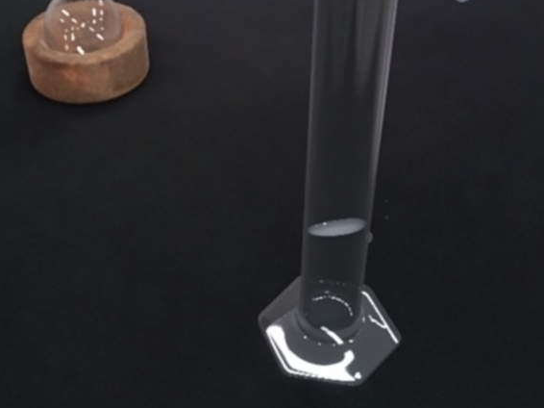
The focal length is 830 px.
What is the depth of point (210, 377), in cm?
35.8
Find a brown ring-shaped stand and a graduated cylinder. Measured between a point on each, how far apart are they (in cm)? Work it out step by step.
Brown ring-shaped stand: at (123, 76), depth ≈ 51.6 cm
Graduated cylinder: at (333, 347), depth ≈ 35.8 cm
Gap in the image plane ≈ 17.2 cm
Depth gap = 51.6 − 35.8 = 15.8 cm
Total distance = √(gap in the image plane² + depth gap²) = √(17.2² + 15.8²) = 23.4 cm
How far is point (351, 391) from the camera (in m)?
0.351
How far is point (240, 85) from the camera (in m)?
0.530
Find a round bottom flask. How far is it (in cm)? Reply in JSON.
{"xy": [66, 20], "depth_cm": 50.3}
